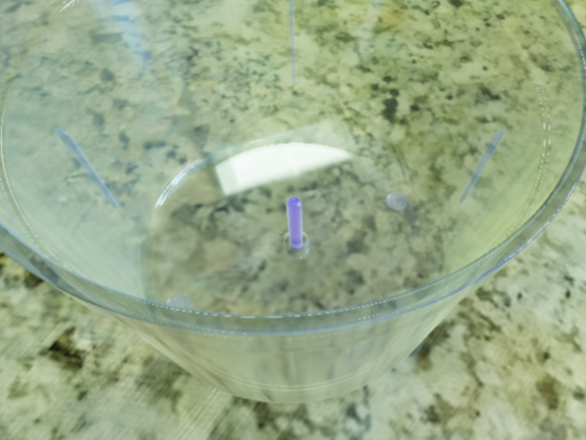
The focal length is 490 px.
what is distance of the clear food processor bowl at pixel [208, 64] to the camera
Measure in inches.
Around 7.2 inches

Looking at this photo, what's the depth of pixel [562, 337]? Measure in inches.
Around 6.8 inches

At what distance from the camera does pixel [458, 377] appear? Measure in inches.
Around 6.6 inches

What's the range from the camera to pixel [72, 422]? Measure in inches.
Around 6.6 inches

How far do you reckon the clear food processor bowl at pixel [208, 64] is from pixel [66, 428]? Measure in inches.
Around 5.2 inches

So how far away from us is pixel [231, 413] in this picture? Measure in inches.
Around 6.5 inches

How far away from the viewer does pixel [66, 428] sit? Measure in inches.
Around 6.5 inches

